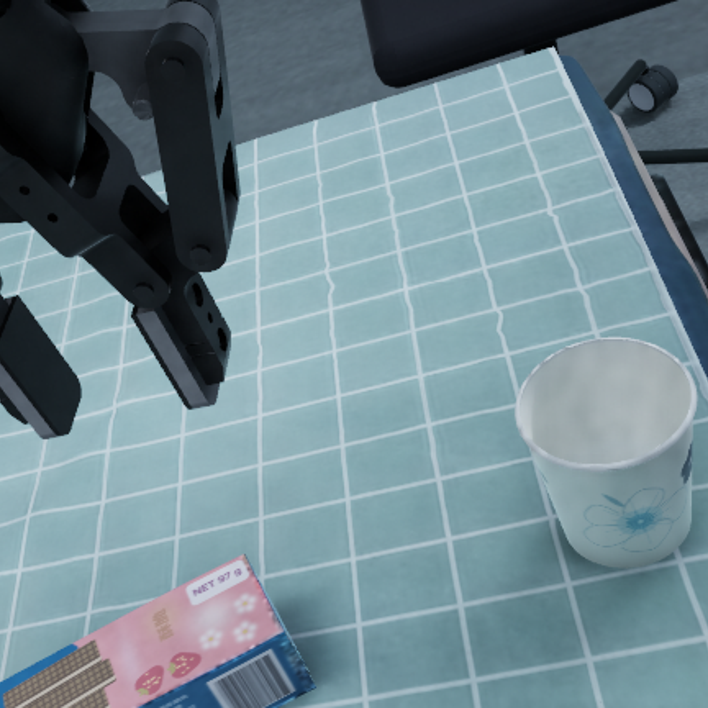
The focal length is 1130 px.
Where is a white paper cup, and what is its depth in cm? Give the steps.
Pixel: (589, 459)
Endpoints: (605, 337), (605, 565)
Span in pixels = 565 − 337 = 228 px
True span ≈ 9.9 cm
Distance from the camera = focal length × true span / span in pixels = 1130 × 9.9 / 228 = 49.1 cm
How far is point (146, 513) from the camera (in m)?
0.630
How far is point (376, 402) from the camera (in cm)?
62.7
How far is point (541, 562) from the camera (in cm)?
51.3
